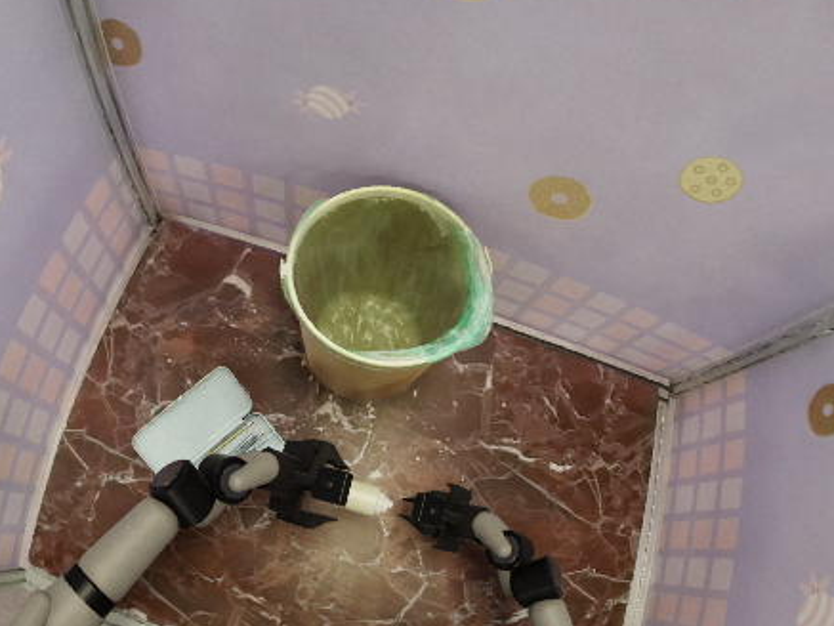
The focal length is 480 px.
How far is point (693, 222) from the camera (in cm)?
58.0
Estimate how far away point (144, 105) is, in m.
0.550
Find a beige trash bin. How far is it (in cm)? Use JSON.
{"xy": [346, 279], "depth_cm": 79.0}
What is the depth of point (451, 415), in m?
0.848
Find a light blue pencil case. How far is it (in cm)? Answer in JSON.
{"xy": [216, 418], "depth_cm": 70.5}
